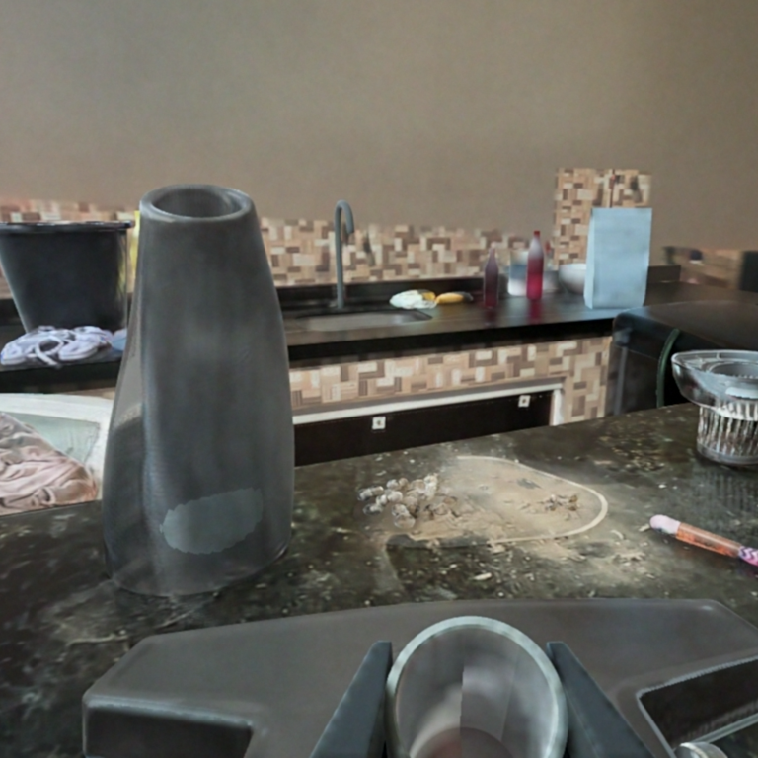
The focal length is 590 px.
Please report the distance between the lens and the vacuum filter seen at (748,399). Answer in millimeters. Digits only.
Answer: 392
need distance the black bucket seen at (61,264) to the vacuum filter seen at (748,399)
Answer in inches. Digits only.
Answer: 52
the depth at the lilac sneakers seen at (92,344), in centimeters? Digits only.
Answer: 119
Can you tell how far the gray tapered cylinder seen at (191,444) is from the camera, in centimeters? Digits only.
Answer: 26
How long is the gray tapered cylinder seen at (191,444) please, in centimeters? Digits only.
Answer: 19
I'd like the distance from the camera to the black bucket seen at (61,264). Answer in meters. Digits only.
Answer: 1.23
